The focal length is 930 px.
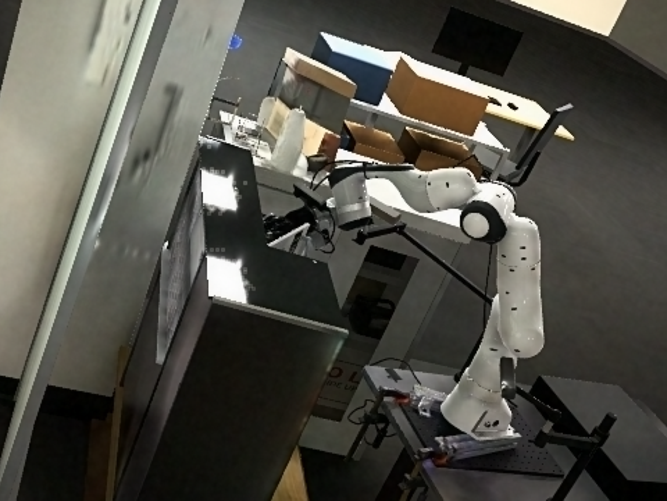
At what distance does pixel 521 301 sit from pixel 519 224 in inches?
8.01

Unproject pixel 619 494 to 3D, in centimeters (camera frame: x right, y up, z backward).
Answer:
(81.4, -69.6, -270.6)

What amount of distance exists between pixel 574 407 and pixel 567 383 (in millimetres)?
141

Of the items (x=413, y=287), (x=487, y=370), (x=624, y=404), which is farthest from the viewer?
(x=413, y=287)

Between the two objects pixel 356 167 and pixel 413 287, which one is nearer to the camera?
pixel 356 167

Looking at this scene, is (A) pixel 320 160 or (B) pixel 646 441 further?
(A) pixel 320 160

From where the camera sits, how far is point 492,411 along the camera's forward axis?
2601mm

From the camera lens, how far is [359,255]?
325.8 cm

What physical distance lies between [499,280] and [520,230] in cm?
15.8

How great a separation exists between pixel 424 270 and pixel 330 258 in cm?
35.1

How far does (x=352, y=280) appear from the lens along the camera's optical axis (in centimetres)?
330.1

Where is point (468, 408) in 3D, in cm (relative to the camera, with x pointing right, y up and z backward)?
(37.3, -43.5, -259.6)

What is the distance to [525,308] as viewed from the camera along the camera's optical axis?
244.7 centimetres

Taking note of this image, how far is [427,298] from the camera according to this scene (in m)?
3.39

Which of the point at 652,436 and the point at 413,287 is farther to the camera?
the point at 413,287

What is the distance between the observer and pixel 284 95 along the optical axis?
3.34 m

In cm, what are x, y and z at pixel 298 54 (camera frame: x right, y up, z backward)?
(-12.3, 68.0, -324.8)

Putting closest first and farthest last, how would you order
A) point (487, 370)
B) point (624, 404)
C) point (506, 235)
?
point (506, 235) < point (487, 370) < point (624, 404)

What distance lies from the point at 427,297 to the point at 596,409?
714 millimetres

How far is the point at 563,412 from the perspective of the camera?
2938 millimetres

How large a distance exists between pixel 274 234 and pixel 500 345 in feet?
2.26

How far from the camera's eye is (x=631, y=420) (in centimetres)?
303.0

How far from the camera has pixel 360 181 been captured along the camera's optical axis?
259.7cm
